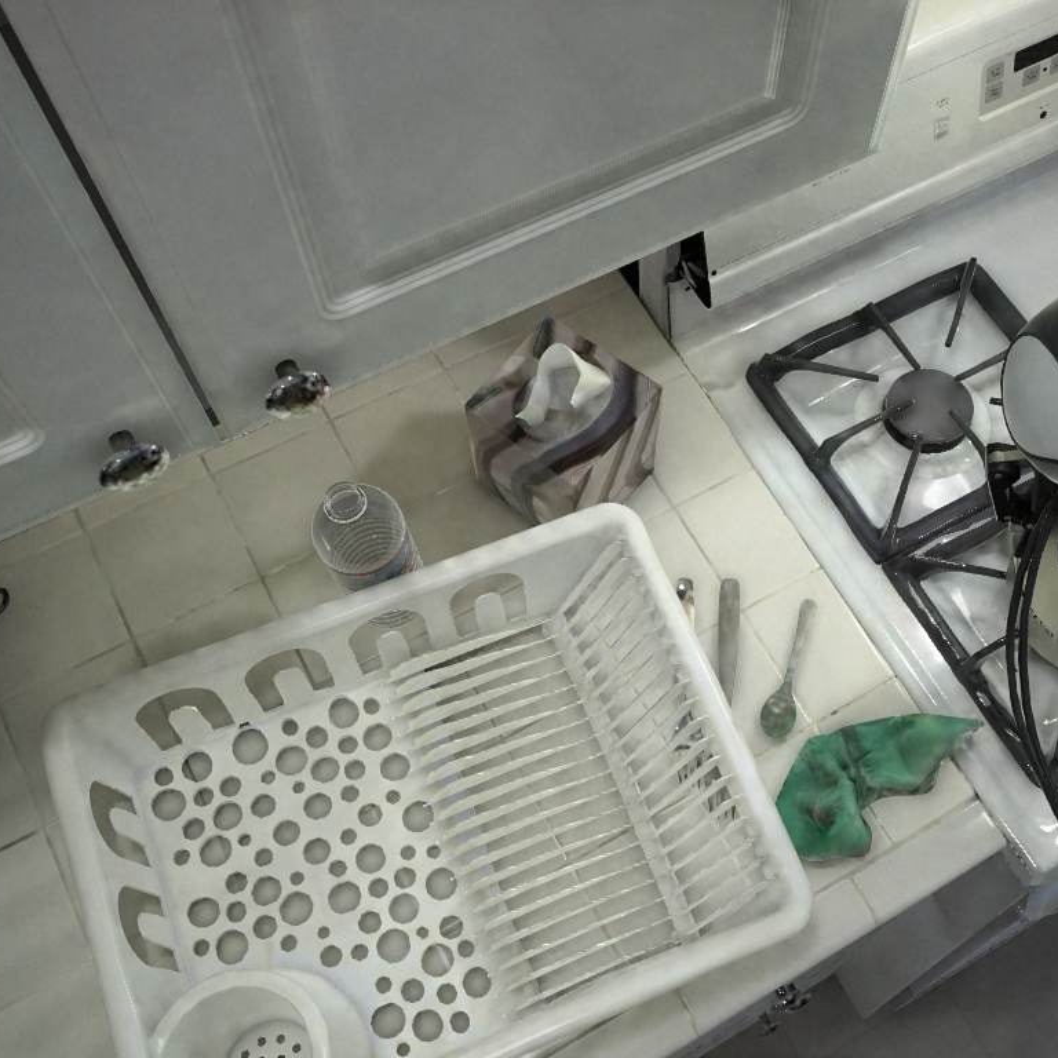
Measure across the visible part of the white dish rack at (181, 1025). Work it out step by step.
Physical span ≈ 45.0 cm
Opposite edges: (91, 949), (734, 717)
Span in pixels = √((734 - 91)² + (949 - 717)²) = 684 px
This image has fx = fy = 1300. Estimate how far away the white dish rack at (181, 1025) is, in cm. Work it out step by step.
Depth = focal length · physical span / span in pixels = 1300 · 45.0 / 684 = 85.5 cm
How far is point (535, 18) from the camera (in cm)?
49.4
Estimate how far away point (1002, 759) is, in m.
1.045
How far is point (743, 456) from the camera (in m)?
1.149
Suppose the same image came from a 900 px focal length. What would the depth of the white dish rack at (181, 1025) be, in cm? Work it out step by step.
Depth = focal length · physical span / span in pixels = 900 · 45.0 / 684 = 59.2 cm
